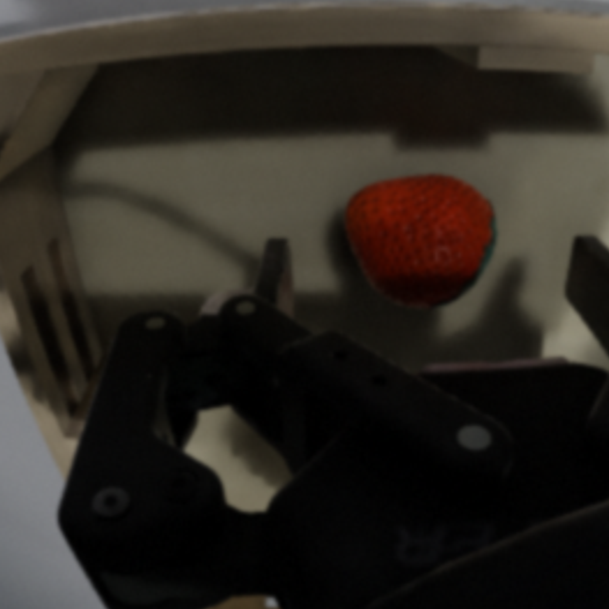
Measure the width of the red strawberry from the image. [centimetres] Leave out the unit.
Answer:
4.3
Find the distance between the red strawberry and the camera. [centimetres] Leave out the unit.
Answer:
15.1
